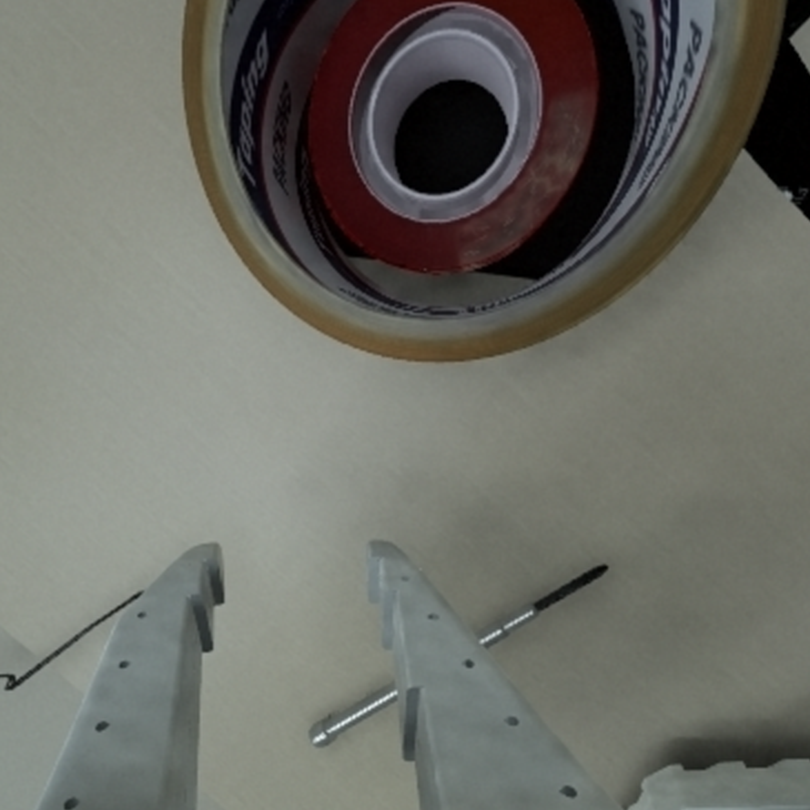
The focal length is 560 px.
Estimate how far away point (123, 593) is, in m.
0.215
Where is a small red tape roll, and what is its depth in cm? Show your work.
Pixel: (500, 16)
Endpoints: (319, 63), (585, 152)
Size in pixels = √((585 - 319)² + (152 - 63)²) = 280 px
Real size ≈ 5.4 cm
Distance = focal length · real size / size in pixels = 560 · 5.4 / 280 = 10.8 cm
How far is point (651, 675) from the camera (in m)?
0.171
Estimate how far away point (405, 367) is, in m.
0.160
